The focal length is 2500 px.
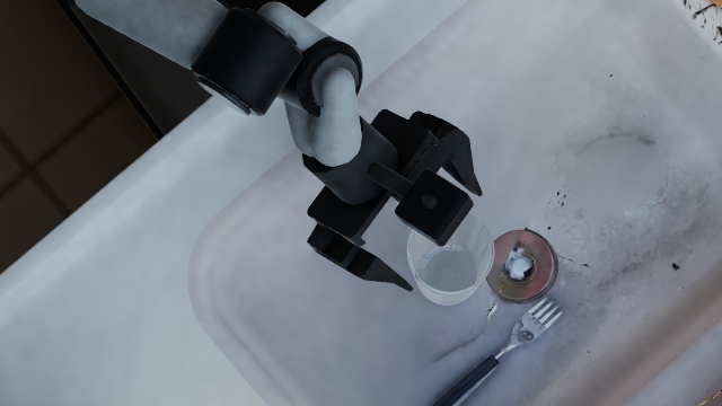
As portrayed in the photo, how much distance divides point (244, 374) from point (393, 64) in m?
0.275

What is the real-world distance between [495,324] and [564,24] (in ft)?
0.854

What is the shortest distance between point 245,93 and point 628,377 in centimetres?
45.0

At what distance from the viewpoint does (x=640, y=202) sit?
82.08 inches

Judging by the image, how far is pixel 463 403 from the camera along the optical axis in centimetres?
206.0

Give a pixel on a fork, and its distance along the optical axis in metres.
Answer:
(529, 324), 2.067 metres

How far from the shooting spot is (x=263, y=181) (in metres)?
1.993

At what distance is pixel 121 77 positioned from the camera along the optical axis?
2.801 meters

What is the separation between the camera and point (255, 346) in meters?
2.010

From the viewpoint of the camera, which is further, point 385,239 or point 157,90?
point 157,90

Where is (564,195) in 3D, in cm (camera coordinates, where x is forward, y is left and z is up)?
(208.7, -17.0, 0.6)

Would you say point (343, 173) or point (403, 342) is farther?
point (403, 342)

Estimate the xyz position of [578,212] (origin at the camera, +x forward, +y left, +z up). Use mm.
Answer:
(2085, -181, -8)

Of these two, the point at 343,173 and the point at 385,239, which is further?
the point at 385,239

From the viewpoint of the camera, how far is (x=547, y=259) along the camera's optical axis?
207.9 centimetres

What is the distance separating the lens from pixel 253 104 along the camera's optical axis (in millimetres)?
1779

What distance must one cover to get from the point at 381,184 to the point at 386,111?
0.301 ft

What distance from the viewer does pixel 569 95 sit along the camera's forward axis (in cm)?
210.0
